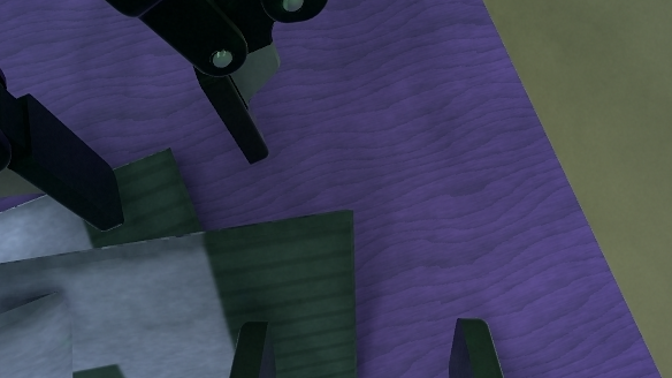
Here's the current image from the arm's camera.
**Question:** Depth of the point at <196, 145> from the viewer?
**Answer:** 17.3 centimeters

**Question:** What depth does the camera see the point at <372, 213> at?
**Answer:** 17.1 centimeters

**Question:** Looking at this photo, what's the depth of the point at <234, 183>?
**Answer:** 17.0 centimeters

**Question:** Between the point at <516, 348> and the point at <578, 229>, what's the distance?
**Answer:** 4.6 centimeters

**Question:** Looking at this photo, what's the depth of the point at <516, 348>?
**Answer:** 16.3 centimeters

